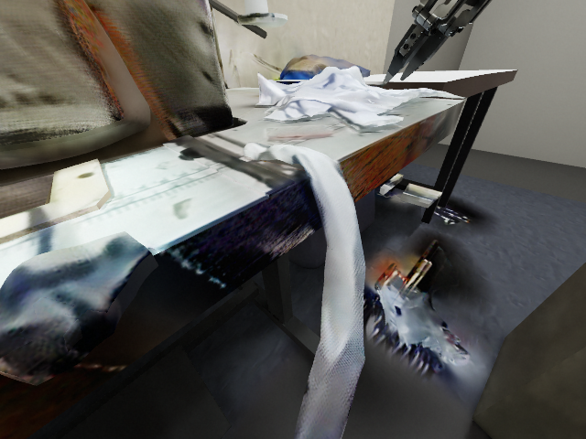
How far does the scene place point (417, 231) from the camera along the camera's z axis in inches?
44.80

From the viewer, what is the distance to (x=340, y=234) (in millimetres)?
107

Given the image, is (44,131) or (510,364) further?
(510,364)

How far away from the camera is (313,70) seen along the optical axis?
0.51 meters

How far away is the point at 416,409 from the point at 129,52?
85.1 cm

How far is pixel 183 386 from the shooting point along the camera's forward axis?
54.0cm

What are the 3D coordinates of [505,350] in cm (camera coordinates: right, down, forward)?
(60.5, 37.3, 61.6)

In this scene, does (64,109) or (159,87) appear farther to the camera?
(159,87)

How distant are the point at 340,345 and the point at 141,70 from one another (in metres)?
0.21

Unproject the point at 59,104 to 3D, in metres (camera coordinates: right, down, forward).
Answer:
(-0.121, -0.060, 0.113)

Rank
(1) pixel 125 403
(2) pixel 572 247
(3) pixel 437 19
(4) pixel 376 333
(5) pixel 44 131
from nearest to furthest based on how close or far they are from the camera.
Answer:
(5) pixel 44 131
(3) pixel 437 19
(1) pixel 125 403
(4) pixel 376 333
(2) pixel 572 247

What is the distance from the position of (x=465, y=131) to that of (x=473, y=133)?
0.24 meters

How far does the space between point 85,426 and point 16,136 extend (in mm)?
690

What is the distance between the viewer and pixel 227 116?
204 mm

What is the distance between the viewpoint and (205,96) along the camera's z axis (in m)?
0.18

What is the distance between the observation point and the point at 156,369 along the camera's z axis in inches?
21.87

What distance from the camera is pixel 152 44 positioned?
14.7cm
